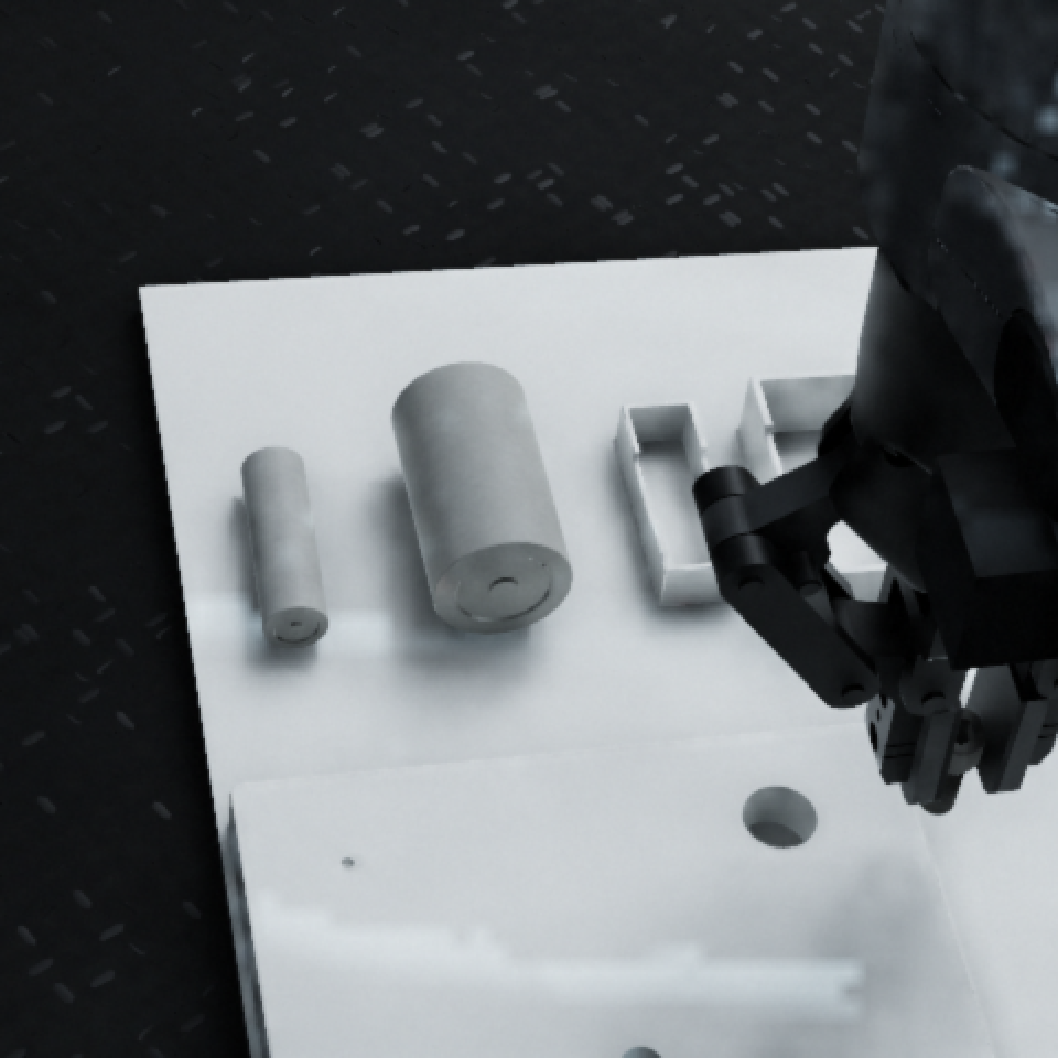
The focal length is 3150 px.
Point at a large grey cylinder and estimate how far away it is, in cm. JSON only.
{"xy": [479, 534], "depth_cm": 71.9}
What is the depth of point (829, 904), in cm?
69.0
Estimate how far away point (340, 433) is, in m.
0.776
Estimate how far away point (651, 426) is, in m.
0.786
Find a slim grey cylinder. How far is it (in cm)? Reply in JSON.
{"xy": [283, 571], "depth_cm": 72.5}
